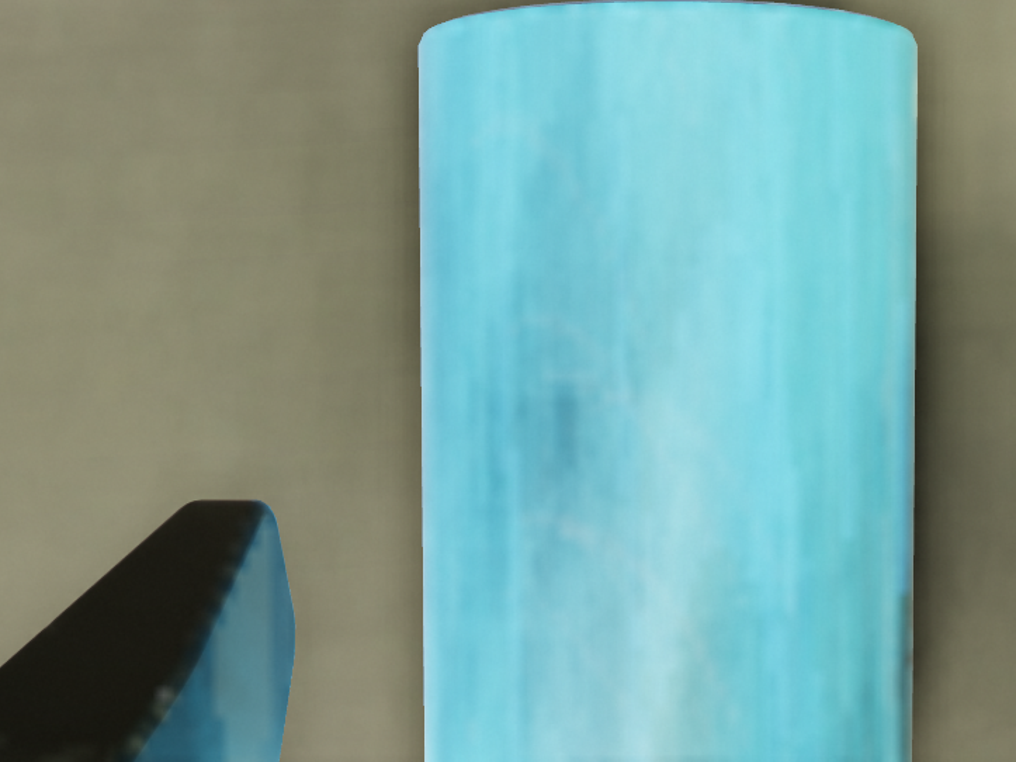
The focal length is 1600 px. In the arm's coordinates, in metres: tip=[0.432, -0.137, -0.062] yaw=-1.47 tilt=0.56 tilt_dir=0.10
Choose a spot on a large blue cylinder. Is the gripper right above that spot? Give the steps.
Large blue cylinder: pixel (640, 473)
Where the gripper would land: (681, 550)
Gap right in the picture ≈ -0.002 m
Gap up in the picture ≈ 0.004 m
Picture right, in the arm's axes = (cos(yaw), sin(yaw)) = (cos(-1.47), sin(-1.47)) = (0.101, -0.995)
Picture up, in the arm's axes = (-sin(yaw), cos(yaw)) = (0.995, 0.101)
Move = gap right * picture right + gap up * picture up = -0.002 * (0.101, -0.995) + 0.004 * (0.995, 0.101) = (0.004, 0.002) m
New position = tip + move = (0.432, -0.137) + (0.004, 0.002) = (0.436, -0.135) m
Length of the move = sqrt(0.004^2 + 0.002^2) = 0.004 m
Lined up (within 0.02 m)? 0.004 < 0.02, so yes
